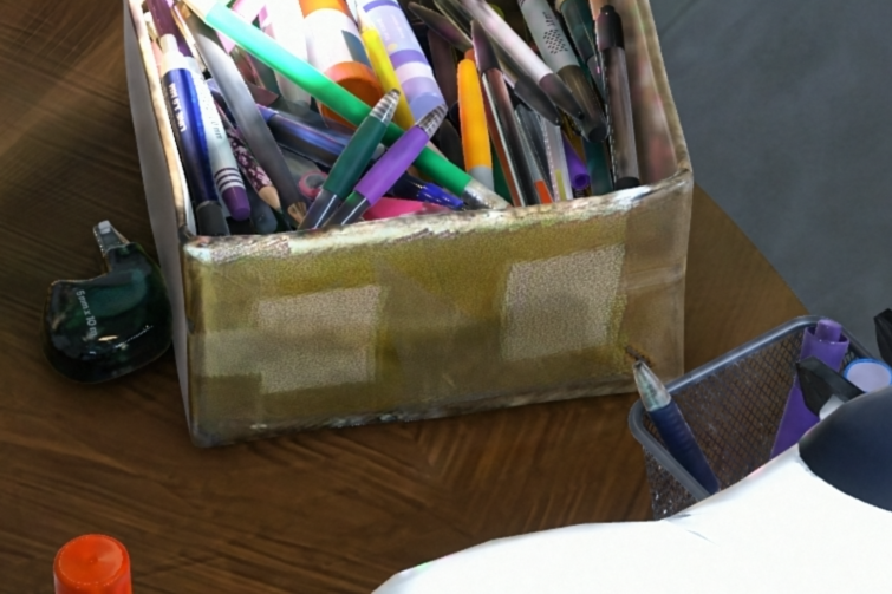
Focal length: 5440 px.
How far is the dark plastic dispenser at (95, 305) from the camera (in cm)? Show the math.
Physical size ~ 5.3 cm
Opposite edges: (59, 279), (161, 355)
Size in pixels = sqrt((161 - 59)**2 + (355 - 279)**2) = 127 px
Depth = focal length * physical size / size in pixels = 5440 * 5.3 / 127 = 227.0 cm
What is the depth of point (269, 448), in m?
2.138
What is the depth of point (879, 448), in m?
1.499
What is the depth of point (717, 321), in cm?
219.8
